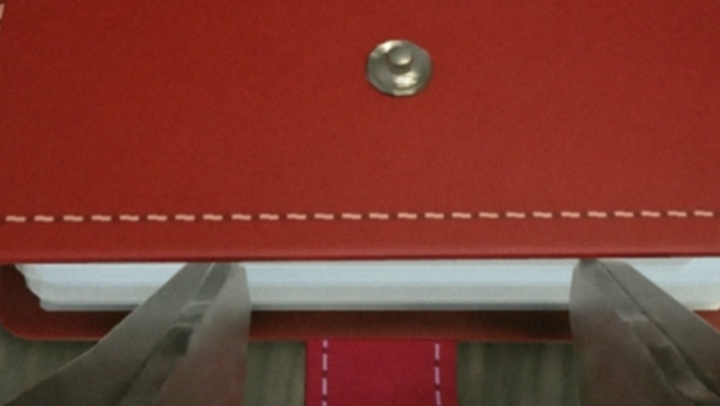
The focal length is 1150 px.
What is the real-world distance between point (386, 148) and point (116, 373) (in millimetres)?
43

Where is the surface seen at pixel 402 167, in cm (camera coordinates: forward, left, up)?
(13.1, -0.5, 0.4)

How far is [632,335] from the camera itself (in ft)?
0.38

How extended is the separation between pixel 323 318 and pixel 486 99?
0.04 m

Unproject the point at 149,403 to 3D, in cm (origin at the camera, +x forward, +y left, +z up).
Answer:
(9.8, 1.8, -1.7)

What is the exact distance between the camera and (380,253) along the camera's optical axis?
0.410ft

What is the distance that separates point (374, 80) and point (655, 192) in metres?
0.04

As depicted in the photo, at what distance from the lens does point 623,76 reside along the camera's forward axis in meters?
0.14

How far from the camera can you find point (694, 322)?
4.60 inches

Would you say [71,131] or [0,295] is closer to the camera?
[71,131]

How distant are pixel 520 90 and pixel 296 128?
27mm

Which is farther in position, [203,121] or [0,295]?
[0,295]

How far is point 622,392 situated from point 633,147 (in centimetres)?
2.9

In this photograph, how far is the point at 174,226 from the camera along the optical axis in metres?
0.13

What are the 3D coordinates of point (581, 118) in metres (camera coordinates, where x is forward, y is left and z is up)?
(0.135, -0.026, 0.010)

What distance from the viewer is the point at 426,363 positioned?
6.26 inches

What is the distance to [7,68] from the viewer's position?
137mm

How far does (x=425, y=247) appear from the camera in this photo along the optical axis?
0.411ft

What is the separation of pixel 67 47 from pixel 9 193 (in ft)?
0.07

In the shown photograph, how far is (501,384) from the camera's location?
6.28 inches

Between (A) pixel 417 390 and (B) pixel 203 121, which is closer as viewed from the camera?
(B) pixel 203 121
